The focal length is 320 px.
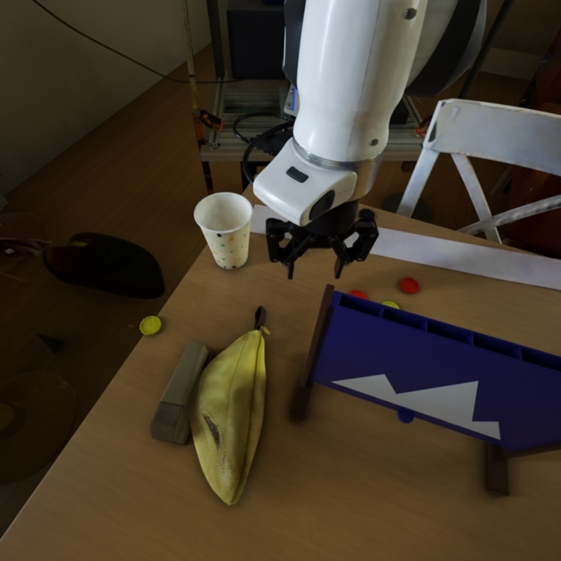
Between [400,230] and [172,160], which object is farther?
[172,160]

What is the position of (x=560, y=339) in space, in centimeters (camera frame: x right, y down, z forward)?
(45.2, 9.4, 52.0)

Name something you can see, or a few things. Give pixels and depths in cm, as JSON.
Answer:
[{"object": "white paper cup", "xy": [221, 234], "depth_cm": 49.0}, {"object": "yellow banana shaped pouch", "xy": [230, 406], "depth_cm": 40.1}, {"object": "chair", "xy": [519, 127], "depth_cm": 60.2}, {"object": "long white strip", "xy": [518, 268], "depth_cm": 59.9}, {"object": "blue gameboard", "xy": [407, 374], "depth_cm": 31.6}, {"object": "yellow disc", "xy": [151, 322], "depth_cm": 51.3}]

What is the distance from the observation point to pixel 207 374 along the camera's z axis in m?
0.433

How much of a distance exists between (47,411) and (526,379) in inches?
51.84

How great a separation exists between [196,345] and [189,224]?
130.2cm

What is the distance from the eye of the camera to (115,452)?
41.2 cm

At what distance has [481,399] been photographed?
307mm

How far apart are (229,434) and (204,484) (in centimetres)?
7.6

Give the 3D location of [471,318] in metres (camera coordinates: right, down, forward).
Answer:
(0.318, 0.064, 0.537)

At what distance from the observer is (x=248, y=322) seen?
0.522 m

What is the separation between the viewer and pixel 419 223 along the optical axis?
25.95 inches

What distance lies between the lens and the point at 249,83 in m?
0.979

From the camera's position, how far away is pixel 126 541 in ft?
1.191

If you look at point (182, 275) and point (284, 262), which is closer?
point (284, 262)

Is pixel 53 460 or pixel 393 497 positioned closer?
pixel 393 497

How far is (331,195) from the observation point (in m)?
0.289

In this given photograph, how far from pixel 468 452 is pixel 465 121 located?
22.44 inches
